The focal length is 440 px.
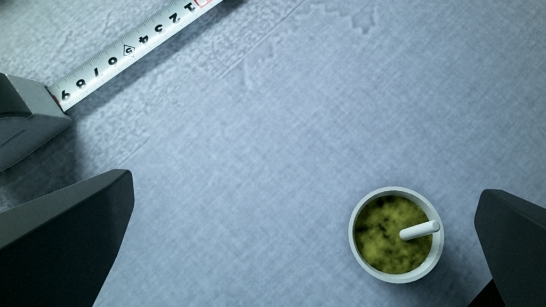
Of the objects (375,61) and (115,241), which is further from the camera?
(375,61)

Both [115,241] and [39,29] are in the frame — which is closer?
[115,241]

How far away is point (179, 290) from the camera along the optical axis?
0.686 feet

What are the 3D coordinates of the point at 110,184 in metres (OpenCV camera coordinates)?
(-0.035, 0.007, 0.095)

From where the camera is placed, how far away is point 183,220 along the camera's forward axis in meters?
0.22

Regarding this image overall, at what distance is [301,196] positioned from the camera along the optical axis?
8.58 inches

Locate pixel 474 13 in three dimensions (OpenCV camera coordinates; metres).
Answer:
(0.108, -0.075, 0.238)

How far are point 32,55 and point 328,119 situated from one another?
6.32 inches

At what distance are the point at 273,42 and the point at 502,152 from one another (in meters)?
0.13

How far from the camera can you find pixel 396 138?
0.22 meters

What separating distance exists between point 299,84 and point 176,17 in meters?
0.07

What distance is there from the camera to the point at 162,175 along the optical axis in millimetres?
221

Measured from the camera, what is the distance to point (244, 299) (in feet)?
0.68

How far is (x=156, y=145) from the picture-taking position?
0.736 ft

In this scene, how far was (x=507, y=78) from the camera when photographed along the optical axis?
230mm

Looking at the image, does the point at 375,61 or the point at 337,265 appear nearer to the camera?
the point at 337,265

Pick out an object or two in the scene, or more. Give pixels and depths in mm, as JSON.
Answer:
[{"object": "small white bowl", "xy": [394, 228], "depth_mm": 195}, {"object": "tape measure", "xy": [31, 103], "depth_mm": 204}]

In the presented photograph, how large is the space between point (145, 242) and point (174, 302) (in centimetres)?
3.2
